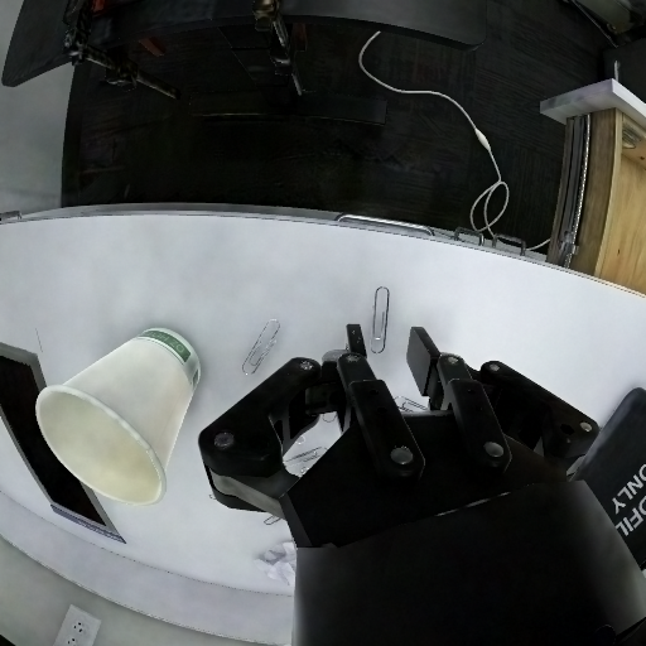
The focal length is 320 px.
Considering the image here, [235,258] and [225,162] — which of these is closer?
[235,258]

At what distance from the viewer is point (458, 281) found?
198 millimetres

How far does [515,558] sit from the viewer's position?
0.028 metres

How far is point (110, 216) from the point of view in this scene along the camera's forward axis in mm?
182

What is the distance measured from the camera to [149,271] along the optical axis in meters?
0.199

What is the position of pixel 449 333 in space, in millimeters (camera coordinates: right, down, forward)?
(90, 8, 212)

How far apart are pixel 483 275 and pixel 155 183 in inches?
44.10

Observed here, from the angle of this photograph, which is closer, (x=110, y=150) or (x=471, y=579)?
(x=471, y=579)

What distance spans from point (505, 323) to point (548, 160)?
113.4 centimetres

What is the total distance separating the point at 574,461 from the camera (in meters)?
0.077

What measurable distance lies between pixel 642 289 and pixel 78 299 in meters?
0.769

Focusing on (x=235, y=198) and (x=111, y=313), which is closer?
(x=111, y=313)

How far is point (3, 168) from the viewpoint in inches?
20.83

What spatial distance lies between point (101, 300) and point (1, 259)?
0.485ft

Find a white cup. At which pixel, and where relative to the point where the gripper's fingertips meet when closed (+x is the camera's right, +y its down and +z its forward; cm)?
[130,385], offset (-13.4, 2.3, -2.8)

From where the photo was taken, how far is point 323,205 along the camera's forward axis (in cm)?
97.4

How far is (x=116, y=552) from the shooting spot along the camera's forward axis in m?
0.402

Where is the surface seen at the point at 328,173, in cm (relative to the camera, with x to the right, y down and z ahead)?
(1.8, -47.6, 93.3)
